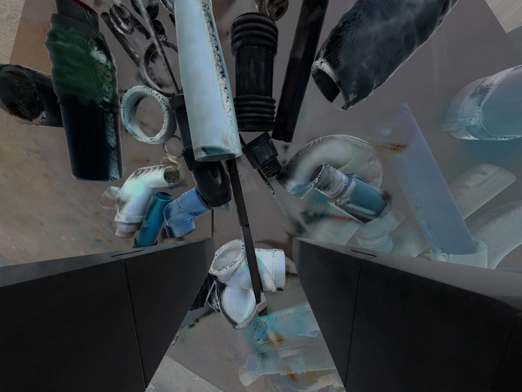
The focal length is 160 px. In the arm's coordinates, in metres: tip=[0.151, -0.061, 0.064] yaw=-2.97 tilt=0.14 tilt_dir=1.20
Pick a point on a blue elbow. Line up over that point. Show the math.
Blue elbow: at (188, 201)
Going straight down, the gripper lands at: (263, 194)
Offset right in the picture ≈ -0.072 m
Offset up in the picture ≈ -0.002 m
Picture right, in the arm's axes = (cos(yaw), sin(yaw)) = (cos(-2.97), sin(-2.97)) = (-0.985, -0.171)
Picture up, in the arm's axes = (-sin(yaw), cos(yaw)) = (0.171, -0.985)
Move = offset right * picture right + offset up * picture up = -0.072 * (-0.985, -0.171) + (-0.002) * (0.171, -0.985) = (0.071, 0.014) m
Target = tip + move = (0.151, -0.061) + (0.071, 0.014) = (0.222, -0.047) m
Distance to move = sqrt(0.071^2 + 0.014^2) = 0.072 m
Lined up before the move (within 0.02 m)? 0.072 >= 0.02, so no
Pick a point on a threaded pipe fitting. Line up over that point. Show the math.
Threaded pipe fitting: at (341, 195)
Going straight down, the gripper lands at: (263, 194)
Offset right in the picture ≈ 0.060 m
Offset up in the picture ≈ 0.017 m
Picture right, in the arm's axes = (cos(yaw), sin(yaw)) = (cos(-2.97), sin(-2.97)) = (-0.985, -0.171)
Picture up, in the arm's axes = (-sin(yaw), cos(yaw)) = (0.171, -0.985)
Move = offset right * picture right + offset up * picture up = 0.060 * (-0.985, -0.171) + 0.017 * (0.171, -0.985) = (-0.056, -0.027) m
Target = tip + move = (0.151, -0.061) + (-0.056, -0.027) = (0.095, -0.088) m
Distance to move = sqrt((-0.056)^2 + (-0.027)^2) = 0.062 m
Lined up before the move (within 0.02 m)? 0.062 >= 0.02, so no
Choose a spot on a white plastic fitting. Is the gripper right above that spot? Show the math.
White plastic fitting: at (128, 214)
Going straight down, the gripper lands at: (263, 194)
Offset right in the picture ≈ -0.140 m
Offset up in the picture ≈ -0.017 m
Picture right, in the arm's axes = (cos(yaw), sin(yaw)) = (cos(-2.97), sin(-2.97)) = (-0.985, -0.171)
Picture up, in the arm's axes = (-sin(yaw), cos(yaw)) = (0.171, -0.985)
Move = offset right * picture right + offset up * picture up = -0.140 * (-0.985, -0.171) + (-0.017) * (0.171, -0.985) = (0.135, 0.041) m
Target = tip + move = (0.151, -0.061) + (0.135, 0.041) = (0.286, -0.020) m
Distance to move = sqrt(0.135^2 + 0.041^2) = 0.141 m
Lined up (within 0.02 m)? 0.141 >= 0.02, so no
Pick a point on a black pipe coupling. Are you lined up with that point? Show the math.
Black pipe coupling: at (256, 45)
Going straight down, the gripper lands at: (263, 194)
Offset right in the picture ≈ -0.004 m
Offset up in the picture ≈ 0.118 m
Picture right, in the arm's axes = (cos(yaw), sin(yaw)) = (cos(-2.97), sin(-2.97)) = (-0.985, -0.171)
Picture up, in the arm's axes = (-sin(yaw), cos(yaw)) = (0.171, -0.985)
Move = offset right * picture right + offset up * picture up = -0.004 * (-0.985, -0.171) + 0.118 * (0.171, -0.985) = (0.024, -0.116) m
Target = tip + move = (0.151, -0.061) + (0.024, -0.116) = (0.175, -0.177) m
Distance to move = sqrt(0.024^2 + (-0.116)^2) = 0.118 m
Lined up (within 0.02 m)? 0.118 >= 0.02, so no
